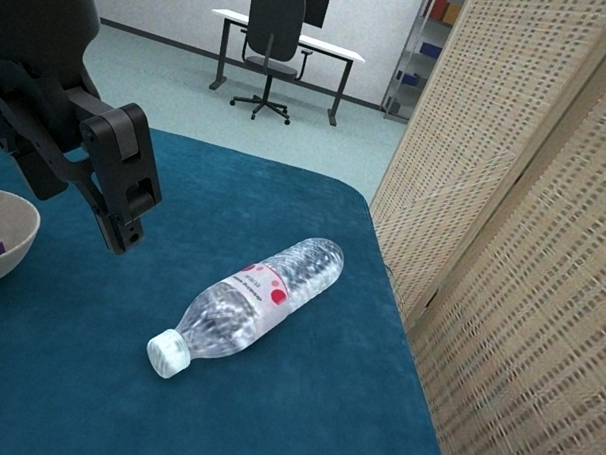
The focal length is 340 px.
<question>camera to the clear bottle @ column 295, row 272 distance pls
Round it. Tell me briefly.</question>
<answer>Close to 0.34 m.</answer>
<question>camera to the spot at column 275, row 299 distance pls
Round it. Tell me briefly.</question>
<answer>Close to 0.31 m.</answer>
<question>camera to the spot at column 39, row 122 distance pls
Round it. Tell me briefly.</question>
<answer>Close to 0.16 m.</answer>
<question>camera to the spot at column 68, row 18 distance pls
Round it. Tell me briefly.</question>
<answer>Close to 0.14 m.</answer>
<question>camera to the spot at column 1, row 30 distance pls
Round it. Tell me briefly.</question>
<answer>Close to 0.12 m.</answer>
<question>camera to the spot at column 20, row 73 distance pls
Round it. Tell me briefly.</question>
<answer>Close to 0.14 m.</answer>
<question>Tell me how far into the scene the spot at column 27, row 210 sits, measured from the camera. Round it. Tell me briefly.</question>
<answer>Around 0.32 m.</answer>
